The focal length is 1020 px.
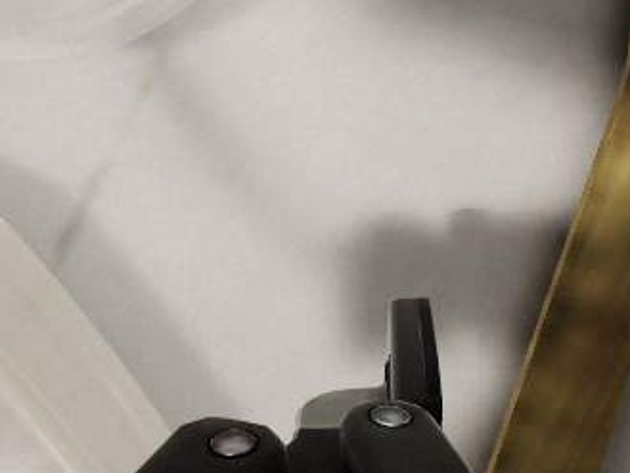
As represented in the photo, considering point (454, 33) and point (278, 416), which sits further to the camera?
point (278, 416)

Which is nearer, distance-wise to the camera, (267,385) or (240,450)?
(240,450)

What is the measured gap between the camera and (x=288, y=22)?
21.9 cm

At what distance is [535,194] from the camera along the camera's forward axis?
0.747 ft

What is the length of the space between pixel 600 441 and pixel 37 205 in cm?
14.3

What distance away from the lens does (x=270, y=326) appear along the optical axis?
248 mm

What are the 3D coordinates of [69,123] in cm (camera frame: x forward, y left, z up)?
(23.3, 5.6, 2.6)

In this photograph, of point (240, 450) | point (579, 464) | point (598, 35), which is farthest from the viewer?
point (579, 464)

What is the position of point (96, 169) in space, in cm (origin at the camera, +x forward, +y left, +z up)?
(23.7, 5.0, 1.6)

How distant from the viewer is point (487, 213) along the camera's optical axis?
9.08 inches

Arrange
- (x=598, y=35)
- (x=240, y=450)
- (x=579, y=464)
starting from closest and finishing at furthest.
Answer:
(x=240, y=450)
(x=598, y=35)
(x=579, y=464)

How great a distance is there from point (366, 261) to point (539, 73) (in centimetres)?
5.9

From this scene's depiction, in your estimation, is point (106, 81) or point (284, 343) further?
point (284, 343)

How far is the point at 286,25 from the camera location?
0.219 meters

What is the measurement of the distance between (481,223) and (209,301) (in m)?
0.068

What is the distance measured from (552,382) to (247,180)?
8.4 cm

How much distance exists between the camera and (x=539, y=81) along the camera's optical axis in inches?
8.57

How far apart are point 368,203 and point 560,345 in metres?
0.054

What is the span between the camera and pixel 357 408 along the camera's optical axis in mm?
124

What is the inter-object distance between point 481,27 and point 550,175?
0.121ft

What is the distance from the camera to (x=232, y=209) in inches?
9.33

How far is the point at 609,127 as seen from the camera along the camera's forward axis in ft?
0.698

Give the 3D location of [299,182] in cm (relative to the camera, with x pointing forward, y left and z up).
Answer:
(23.3, 0.3, 1.2)
